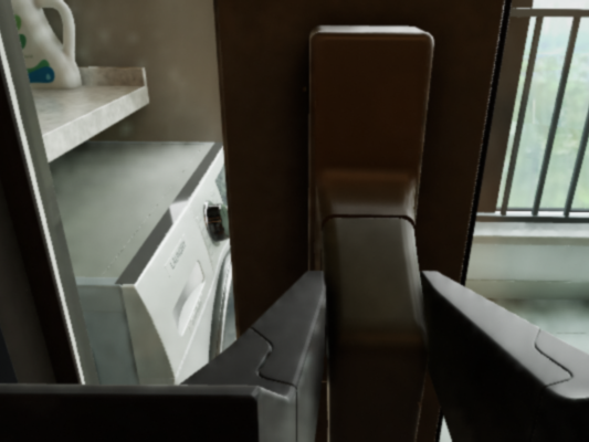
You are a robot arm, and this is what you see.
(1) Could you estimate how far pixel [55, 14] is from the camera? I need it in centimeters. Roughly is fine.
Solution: 104 cm
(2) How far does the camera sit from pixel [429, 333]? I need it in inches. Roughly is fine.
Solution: 4 in
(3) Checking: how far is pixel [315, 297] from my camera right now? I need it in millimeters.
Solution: 92 mm
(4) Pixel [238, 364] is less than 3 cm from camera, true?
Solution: No
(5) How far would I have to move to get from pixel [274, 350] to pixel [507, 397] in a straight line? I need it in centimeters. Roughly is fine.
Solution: 3 cm
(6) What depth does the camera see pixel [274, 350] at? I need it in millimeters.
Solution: 71 mm
